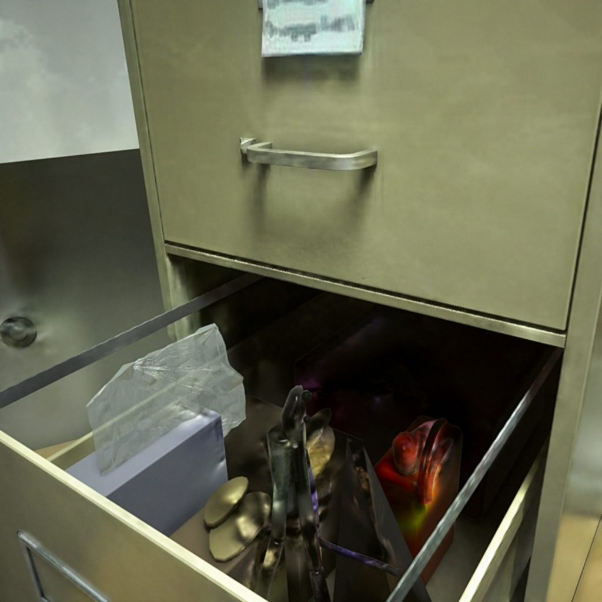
Please verify whether the lens is less than 400 millimeters from the spot at pixel (x=588, y=153). Reply YES or NO.
YES

Please verify whether the lens is less than 140 millimeters from the spot at pixel (x=47, y=588). Reply YES or NO.
NO

Please verify whether the lens is less than 100 millimeters from the spot at pixel (x=585, y=254). Reply YES or NO.
NO

Please verify whether the lens is less than 540 millimeters from the spot at pixel (x=52, y=572). Reply YES or NO.
YES

